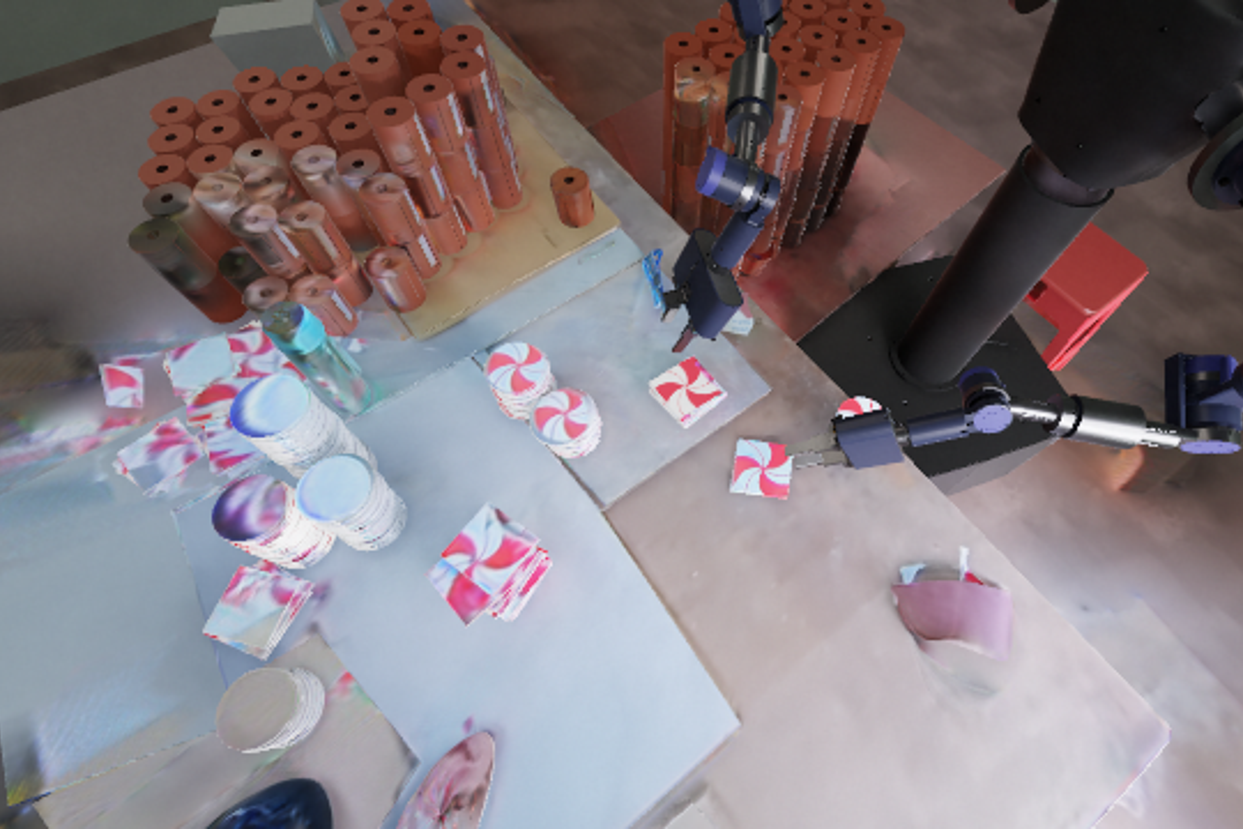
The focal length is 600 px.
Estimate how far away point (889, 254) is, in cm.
163.4
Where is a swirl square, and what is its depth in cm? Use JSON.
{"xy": [774, 468], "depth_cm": 106.4}
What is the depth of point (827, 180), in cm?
149.7
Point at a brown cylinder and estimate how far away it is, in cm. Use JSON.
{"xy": [199, 164], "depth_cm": 108.8}
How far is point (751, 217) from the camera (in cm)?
84.2
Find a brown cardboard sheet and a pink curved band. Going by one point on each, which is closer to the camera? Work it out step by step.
Brown cardboard sheet: at (539, 245), depth ≈ 127.1 cm
Pink curved band: at (928, 615), depth ≈ 95.0 cm
Comparison: 95.0 < 127.1
Answer: pink curved band
